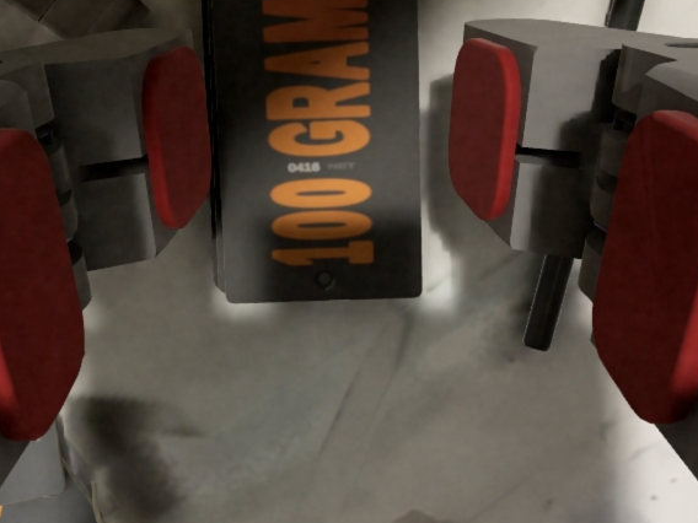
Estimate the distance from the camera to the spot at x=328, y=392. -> 189 mm
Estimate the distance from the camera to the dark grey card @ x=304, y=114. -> 157 mm
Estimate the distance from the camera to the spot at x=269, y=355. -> 188 mm
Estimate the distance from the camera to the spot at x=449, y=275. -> 189 mm
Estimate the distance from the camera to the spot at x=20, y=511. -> 181 mm
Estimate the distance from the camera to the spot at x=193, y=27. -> 179 mm
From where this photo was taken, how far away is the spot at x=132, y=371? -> 186 mm
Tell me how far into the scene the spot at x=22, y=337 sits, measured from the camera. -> 61 mm
